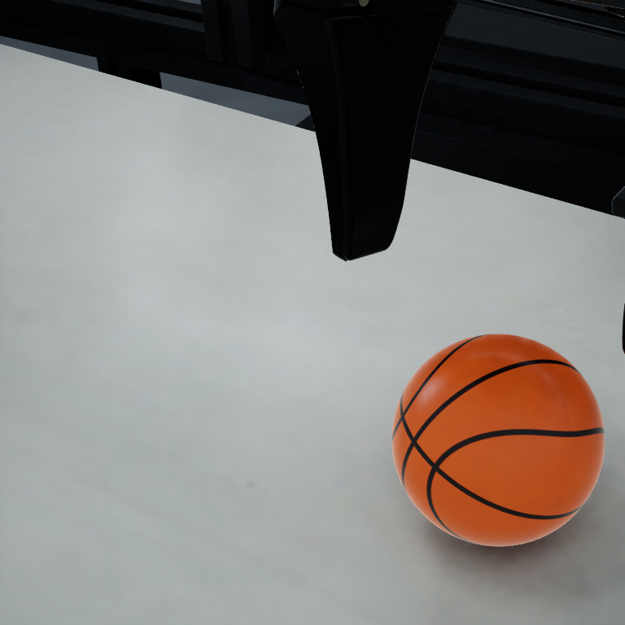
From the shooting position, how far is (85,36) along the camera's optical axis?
0.873m

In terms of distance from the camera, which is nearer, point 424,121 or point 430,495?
point 430,495

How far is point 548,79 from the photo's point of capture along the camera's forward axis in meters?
0.735

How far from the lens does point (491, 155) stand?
43.07 inches

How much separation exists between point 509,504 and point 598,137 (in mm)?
339

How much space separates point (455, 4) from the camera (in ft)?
1.420

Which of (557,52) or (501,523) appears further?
(557,52)

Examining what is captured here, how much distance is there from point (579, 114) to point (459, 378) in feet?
1.050

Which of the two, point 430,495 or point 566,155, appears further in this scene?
point 566,155

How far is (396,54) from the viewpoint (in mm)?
418

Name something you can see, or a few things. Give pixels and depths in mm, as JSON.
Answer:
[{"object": "orange ball", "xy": [513, 468], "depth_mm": 408}]

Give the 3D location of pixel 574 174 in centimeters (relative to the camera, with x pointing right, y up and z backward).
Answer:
(18.0, 9.5, -106.1)

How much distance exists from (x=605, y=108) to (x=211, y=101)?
1750mm

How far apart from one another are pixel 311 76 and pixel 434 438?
0.103 meters

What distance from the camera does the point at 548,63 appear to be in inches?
29.32

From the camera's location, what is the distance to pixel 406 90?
42.7cm

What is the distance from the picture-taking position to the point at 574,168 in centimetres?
106.9

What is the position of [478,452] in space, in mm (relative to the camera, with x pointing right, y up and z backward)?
(44, -37, -409)
